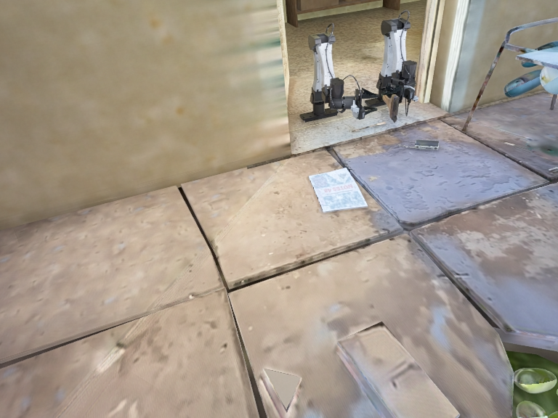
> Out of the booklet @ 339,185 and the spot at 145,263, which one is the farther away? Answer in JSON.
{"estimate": "booklet @ 339,185"}
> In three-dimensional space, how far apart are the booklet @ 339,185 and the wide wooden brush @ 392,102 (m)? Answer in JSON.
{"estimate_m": 0.43}
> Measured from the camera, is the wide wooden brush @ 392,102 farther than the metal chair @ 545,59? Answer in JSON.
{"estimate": true}
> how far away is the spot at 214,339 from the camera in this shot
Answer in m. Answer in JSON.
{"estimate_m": 0.89}
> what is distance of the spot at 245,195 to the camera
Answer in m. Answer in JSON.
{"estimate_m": 1.38}
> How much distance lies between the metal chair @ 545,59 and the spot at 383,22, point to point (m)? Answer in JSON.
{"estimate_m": 0.74}
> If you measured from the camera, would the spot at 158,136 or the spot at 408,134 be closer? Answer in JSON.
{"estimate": "spot at 158,136"}
